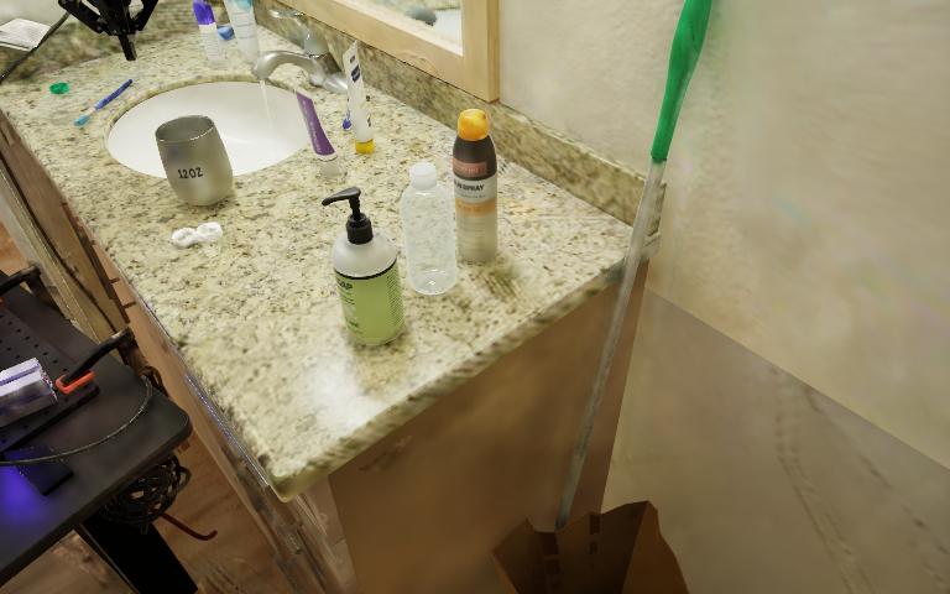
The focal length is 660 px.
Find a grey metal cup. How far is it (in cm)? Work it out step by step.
Location: (201, 160)
Edges: (180, 116), (210, 204)
Size in the image = √((210 - 180)² + (204 - 116)²) = 93 px
Real size ≈ 12.7 cm
Distance = focal length × real size / size in the image = 660 × 12.7 / 93 = 90.1 cm
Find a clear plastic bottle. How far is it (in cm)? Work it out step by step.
Location: (432, 220)
Edges: (404, 241), (453, 237)
Size in the image = √((453 - 404)² + (241 - 237)²) = 49 px
Real size ≈ 5.6 cm
Distance = focal length × real size / size in the image = 660 × 5.6 / 49 = 75.4 cm
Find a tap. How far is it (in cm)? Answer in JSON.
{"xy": [325, 77], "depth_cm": 123.6}
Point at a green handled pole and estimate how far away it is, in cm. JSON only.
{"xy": [690, 32], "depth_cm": 66.9}
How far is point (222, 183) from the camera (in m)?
0.94
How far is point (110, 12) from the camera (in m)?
0.89
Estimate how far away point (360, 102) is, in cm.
100.0
